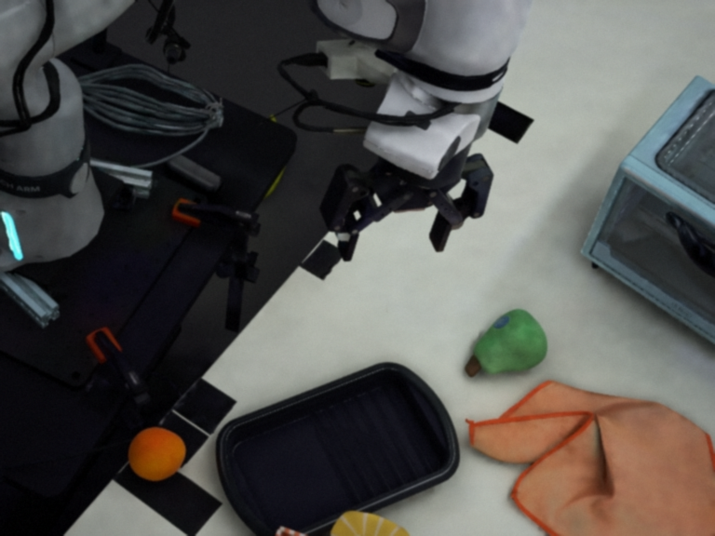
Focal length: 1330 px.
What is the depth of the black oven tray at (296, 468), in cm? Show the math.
Real size ≈ 25.8 cm
Edge pixels: (226, 496), (447, 411)
Size in the image = √((447 − 226)² + (496 − 411)²) = 237 px
Distance = focal length × real size / size in the image = 1330 × 25.8 / 237 = 144.8 cm
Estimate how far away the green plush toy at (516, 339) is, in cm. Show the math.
Real size ≈ 8.1 cm
Edge pixels: (474, 345), (546, 336)
Size in the image = √((546 − 474)² + (345 − 336)²) = 73 px
Distance = focal length × real size / size in the image = 1330 × 8.1 / 73 = 147.6 cm
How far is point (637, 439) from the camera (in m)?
1.461
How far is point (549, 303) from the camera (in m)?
1.576
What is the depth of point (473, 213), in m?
1.200
